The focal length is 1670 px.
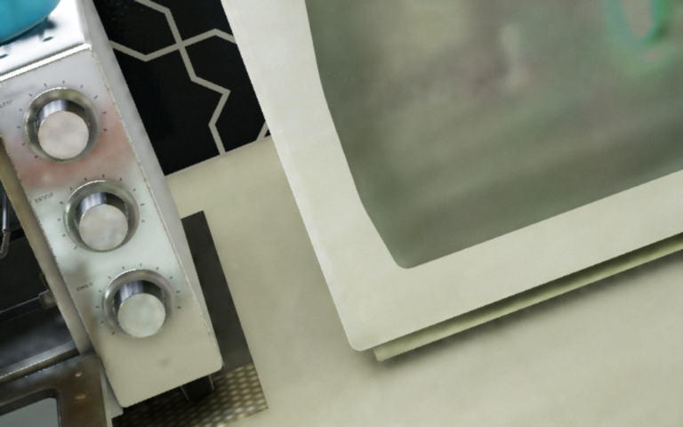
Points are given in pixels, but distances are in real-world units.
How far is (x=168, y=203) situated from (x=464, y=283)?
10.49 inches

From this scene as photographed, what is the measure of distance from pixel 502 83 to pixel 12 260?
0.43m

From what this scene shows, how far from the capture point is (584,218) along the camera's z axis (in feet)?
3.29

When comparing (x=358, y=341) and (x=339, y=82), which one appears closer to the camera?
(x=339, y=82)

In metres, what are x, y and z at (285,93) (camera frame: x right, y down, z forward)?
(-0.031, -0.067, 0.945)

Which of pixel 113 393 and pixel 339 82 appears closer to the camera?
pixel 339 82

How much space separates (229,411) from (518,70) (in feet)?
0.93

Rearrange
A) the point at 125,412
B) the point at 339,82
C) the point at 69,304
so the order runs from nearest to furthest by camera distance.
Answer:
the point at 339,82, the point at 69,304, the point at 125,412

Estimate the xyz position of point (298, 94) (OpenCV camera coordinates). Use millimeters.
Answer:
(-24, -67, 946)

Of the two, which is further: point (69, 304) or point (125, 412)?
point (125, 412)

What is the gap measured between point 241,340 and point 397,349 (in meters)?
0.14

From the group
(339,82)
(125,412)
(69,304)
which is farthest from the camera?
(125,412)

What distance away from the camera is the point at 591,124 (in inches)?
38.47

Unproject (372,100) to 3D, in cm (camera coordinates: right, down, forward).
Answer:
(1.7, -6.4, 95.2)

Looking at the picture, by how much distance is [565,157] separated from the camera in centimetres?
98.3

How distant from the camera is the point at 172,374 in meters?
1.03

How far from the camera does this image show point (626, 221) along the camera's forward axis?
1007 mm

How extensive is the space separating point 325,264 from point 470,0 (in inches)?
7.00

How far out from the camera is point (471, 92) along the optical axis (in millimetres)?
959

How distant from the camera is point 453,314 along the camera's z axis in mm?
1017

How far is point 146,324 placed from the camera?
3.261 feet

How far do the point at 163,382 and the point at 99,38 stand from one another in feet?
0.78

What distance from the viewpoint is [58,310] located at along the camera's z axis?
1107 mm
